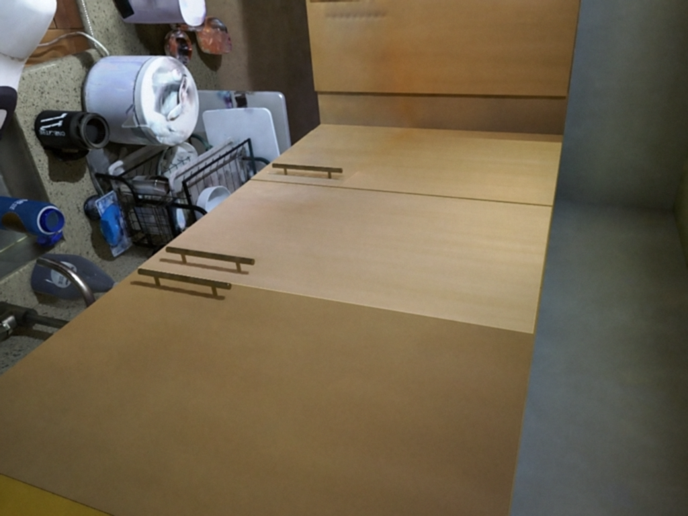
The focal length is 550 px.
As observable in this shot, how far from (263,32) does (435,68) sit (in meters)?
0.808

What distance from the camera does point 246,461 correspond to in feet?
2.211

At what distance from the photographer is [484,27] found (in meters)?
1.495

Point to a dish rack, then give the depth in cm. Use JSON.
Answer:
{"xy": [224, 163], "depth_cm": 190.8}

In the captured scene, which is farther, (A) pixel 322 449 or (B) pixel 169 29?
(B) pixel 169 29

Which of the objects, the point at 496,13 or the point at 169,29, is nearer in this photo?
the point at 496,13

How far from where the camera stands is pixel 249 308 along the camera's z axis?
0.953 metres

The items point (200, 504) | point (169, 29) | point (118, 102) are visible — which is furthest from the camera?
point (169, 29)

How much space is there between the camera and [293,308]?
3.088 feet

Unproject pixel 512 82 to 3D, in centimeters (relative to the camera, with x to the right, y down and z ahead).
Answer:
(47.4, -49.5, 154.0)

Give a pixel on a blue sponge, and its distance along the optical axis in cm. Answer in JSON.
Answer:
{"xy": [113, 228], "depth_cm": 170.5}

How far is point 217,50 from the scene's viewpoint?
2.045 m

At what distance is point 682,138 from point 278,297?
149.5 cm

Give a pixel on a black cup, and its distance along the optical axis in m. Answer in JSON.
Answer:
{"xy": [78, 123], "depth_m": 1.450}

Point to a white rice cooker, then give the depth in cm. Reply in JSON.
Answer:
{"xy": [139, 92], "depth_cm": 154.0}

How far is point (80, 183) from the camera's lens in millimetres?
1673

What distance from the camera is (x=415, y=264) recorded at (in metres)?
1.035

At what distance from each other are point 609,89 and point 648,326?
0.816 m

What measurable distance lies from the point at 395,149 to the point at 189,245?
2.249 ft

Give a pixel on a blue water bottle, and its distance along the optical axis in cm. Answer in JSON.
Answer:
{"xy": [36, 223], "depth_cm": 143.6}

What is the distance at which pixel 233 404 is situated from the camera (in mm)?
757

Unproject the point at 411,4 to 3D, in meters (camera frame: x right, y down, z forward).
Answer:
(0.189, -0.711, 1.534)
